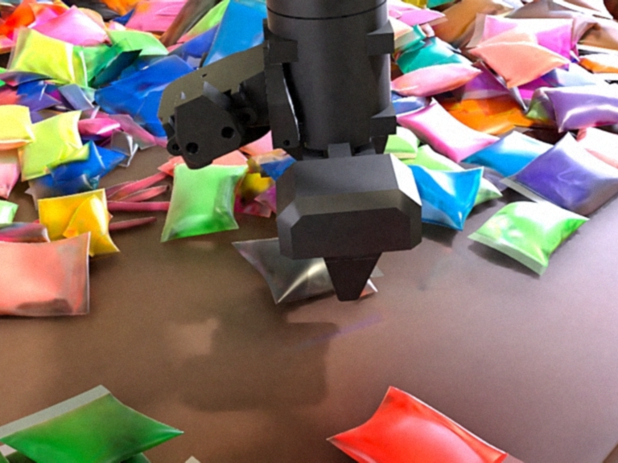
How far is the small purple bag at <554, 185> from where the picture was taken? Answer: Approx. 589mm
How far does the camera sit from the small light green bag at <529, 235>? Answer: Approx. 539mm
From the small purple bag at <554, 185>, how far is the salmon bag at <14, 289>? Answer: Approx. 338mm
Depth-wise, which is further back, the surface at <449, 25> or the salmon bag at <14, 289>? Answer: The surface at <449, 25>
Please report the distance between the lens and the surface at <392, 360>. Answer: Approx. 481mm
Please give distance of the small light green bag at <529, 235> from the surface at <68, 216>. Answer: Approx. 286mm
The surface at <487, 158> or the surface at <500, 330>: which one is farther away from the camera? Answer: The surface at <487, 158>
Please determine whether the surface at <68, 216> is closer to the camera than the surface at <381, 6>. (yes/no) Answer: No
